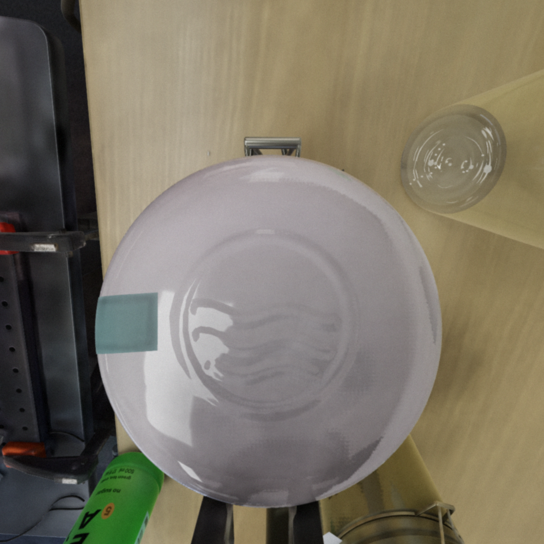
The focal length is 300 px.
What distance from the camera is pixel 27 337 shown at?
0.310 m

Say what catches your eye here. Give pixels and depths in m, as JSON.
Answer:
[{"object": "pale canister", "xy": [313, 321], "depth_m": 0.076}]

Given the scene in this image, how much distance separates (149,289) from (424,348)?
0.073 metres

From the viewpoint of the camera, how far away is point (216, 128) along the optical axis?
0.239m

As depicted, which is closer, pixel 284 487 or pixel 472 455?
pixel 284 487

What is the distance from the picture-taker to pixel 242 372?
0.248 feet

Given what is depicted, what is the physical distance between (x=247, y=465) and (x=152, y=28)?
0.282m

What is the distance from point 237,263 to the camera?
0.080 m

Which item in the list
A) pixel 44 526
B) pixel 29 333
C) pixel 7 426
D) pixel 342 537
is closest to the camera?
pixel 342 537

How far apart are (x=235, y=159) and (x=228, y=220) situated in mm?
19

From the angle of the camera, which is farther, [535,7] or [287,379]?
[535,7]

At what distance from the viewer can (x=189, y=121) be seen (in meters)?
0.238

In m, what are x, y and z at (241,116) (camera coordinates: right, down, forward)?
(-0.025, -0.126, 0.235)

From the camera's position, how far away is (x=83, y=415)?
355 millimetres

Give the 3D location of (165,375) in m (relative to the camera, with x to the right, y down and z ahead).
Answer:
(-0.027, 0.026, 0.077)

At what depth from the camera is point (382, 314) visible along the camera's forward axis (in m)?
0.075

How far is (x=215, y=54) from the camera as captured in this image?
22.2 cm

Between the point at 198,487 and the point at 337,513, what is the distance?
0.173 meters
